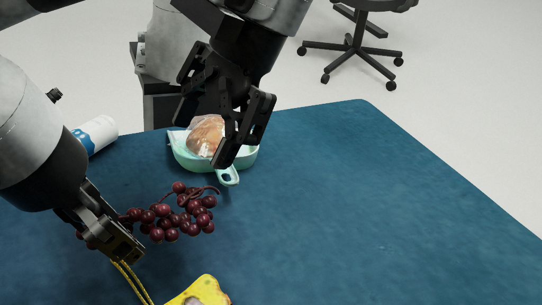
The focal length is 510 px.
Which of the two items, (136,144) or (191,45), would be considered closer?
(136,144)

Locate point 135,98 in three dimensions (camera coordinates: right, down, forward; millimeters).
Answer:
(-639, -254, 2390)

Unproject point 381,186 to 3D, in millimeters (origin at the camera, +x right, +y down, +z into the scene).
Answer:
(179, 54, 815)

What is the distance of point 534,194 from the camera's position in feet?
6.914

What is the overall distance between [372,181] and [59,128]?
54.8cm

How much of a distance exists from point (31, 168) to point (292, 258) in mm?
377

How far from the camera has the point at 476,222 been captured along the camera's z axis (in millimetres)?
767

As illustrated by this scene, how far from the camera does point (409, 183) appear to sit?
830mm

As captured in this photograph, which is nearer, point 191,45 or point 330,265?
point 330,265

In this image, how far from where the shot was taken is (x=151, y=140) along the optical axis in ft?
2.787

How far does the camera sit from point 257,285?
0.618 meters

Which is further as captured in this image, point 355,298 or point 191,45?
point 191,45

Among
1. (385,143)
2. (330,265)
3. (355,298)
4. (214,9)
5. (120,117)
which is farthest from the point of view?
(120,117)

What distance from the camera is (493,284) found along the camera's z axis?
2.179 feet

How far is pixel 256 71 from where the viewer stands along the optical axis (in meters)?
0.531

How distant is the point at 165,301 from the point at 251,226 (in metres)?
0.167

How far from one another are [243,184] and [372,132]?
11.91 inches

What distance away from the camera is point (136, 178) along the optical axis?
761mm

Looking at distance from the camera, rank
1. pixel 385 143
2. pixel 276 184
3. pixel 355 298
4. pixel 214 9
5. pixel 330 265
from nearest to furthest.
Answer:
pixel 214 9, pixel 355 298, pixel 330 265, pixel 276 184, pixel 385 143

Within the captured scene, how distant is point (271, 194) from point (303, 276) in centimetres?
16.3

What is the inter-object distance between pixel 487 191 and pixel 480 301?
1.582 meters

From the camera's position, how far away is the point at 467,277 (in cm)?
66.9

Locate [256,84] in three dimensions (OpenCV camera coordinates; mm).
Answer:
(-16, -73, 541)
